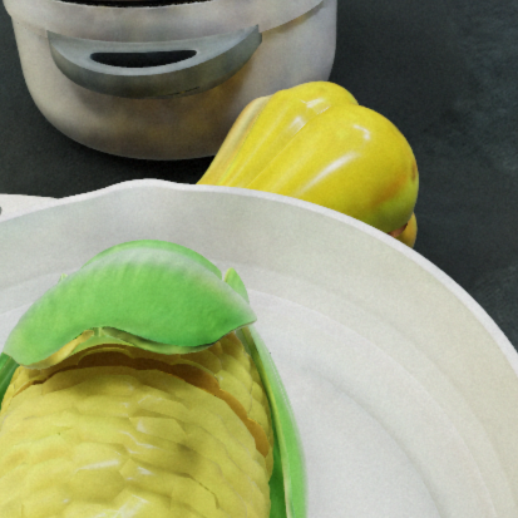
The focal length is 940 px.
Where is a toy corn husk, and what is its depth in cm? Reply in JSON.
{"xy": [133, 311], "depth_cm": 10.8}
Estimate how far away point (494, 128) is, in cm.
29.8
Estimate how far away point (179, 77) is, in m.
0.250
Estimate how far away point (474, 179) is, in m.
0.276
